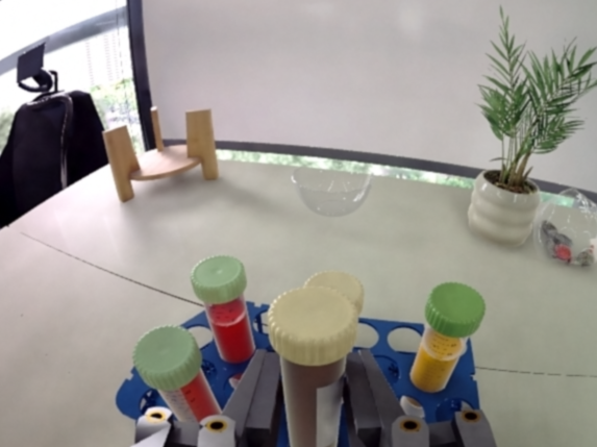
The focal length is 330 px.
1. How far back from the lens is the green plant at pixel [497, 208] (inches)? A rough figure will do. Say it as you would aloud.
fifteen inches
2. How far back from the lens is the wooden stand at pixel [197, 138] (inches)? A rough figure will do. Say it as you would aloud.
twenty-three inches
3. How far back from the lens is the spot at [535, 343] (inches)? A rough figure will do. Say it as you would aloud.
ten inches
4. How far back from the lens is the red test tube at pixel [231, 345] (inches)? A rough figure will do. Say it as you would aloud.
eight inches
